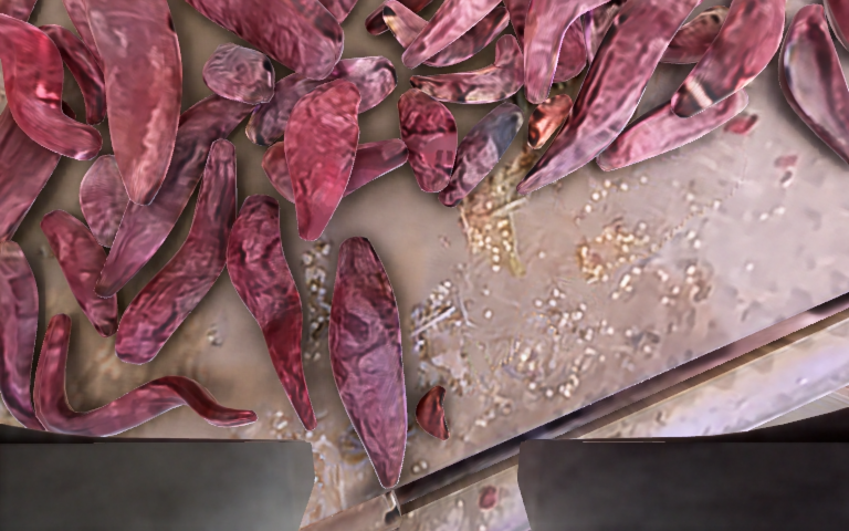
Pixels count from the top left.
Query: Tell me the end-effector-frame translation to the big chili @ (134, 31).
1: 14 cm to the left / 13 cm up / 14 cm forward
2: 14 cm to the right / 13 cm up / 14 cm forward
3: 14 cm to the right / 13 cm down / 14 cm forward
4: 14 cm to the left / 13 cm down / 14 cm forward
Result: 1: 14 cm to the left / 13 cm up / 14 cm forward
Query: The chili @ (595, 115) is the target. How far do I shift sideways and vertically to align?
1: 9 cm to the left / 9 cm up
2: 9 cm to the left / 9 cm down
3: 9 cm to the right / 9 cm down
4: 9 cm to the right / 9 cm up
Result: 4: 9 cm to the right / 9 cm up
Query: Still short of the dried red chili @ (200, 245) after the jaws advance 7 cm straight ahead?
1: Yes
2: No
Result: 1: Yes
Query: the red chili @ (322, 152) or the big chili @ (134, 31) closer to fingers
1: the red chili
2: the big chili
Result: 1: the red chili
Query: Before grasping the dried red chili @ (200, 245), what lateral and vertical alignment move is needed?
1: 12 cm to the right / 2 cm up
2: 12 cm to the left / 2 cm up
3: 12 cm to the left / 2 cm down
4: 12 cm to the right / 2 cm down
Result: 2: 12 cm to the left / 2 cm up
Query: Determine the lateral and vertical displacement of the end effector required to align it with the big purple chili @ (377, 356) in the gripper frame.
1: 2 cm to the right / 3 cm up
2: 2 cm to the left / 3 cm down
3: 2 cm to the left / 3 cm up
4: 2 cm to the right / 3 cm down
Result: 2: 2 cm to the left / 3 cm down
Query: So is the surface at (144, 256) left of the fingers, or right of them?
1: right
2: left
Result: 2: left
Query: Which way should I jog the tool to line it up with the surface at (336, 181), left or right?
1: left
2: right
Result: 1: left
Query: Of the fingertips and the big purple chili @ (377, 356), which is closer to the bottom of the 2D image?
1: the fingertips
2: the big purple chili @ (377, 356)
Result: 1: the fingertips
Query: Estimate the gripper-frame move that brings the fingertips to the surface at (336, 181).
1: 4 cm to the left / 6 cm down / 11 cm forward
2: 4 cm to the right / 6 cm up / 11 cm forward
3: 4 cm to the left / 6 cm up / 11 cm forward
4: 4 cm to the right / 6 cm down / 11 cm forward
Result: 3: 4 cm to the left / 6 cm up / 11 cm forward
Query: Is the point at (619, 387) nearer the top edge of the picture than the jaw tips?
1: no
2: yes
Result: 2: yes
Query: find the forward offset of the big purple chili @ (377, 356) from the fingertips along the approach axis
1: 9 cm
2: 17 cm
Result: 1: 9 cm
